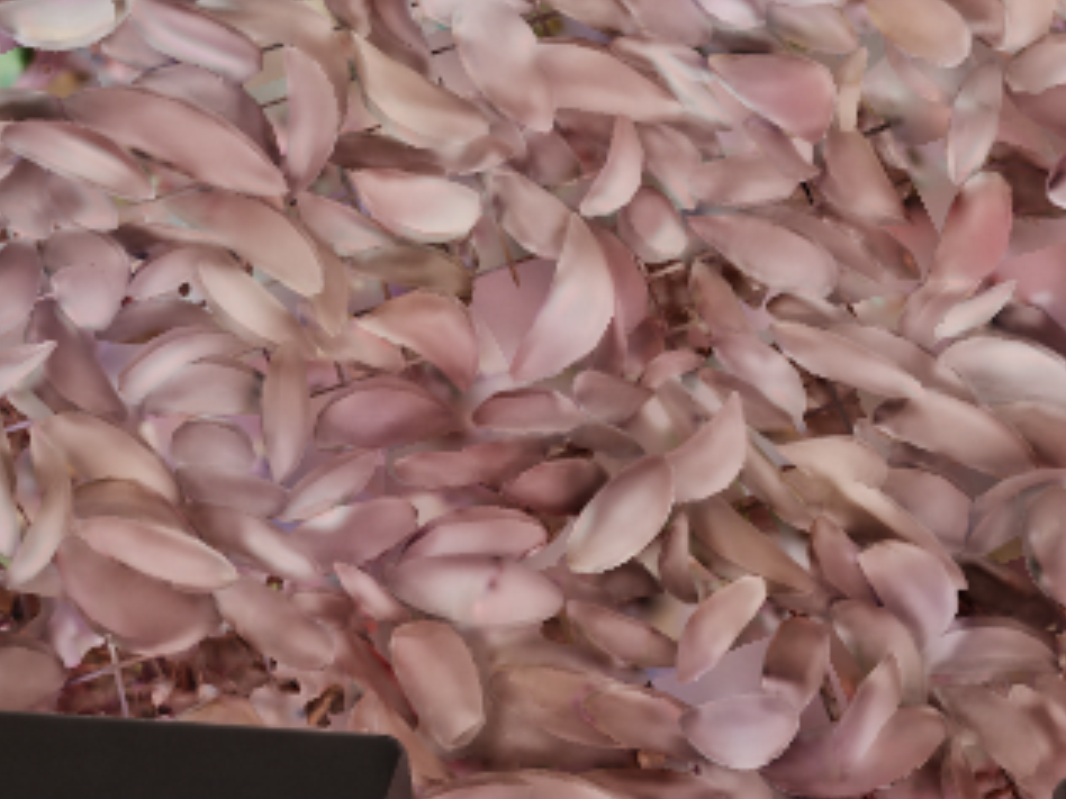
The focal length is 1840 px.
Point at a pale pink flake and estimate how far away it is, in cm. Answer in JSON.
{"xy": [72, 160], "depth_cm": 31.2}
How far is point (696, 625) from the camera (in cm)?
28.5
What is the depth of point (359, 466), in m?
0.306
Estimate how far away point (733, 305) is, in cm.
32.0
